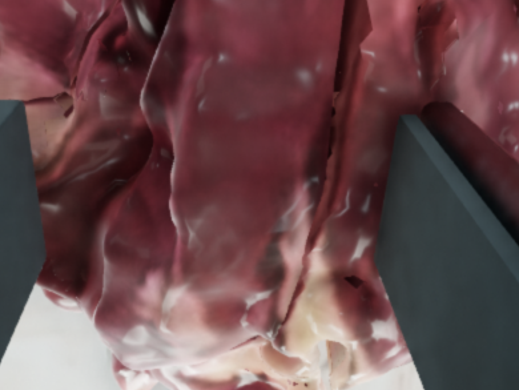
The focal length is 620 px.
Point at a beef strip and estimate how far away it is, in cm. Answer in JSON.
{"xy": [250, 16], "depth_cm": 6.3}
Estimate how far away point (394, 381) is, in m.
0.21
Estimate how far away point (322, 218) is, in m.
0.08
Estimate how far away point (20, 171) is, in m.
0.07
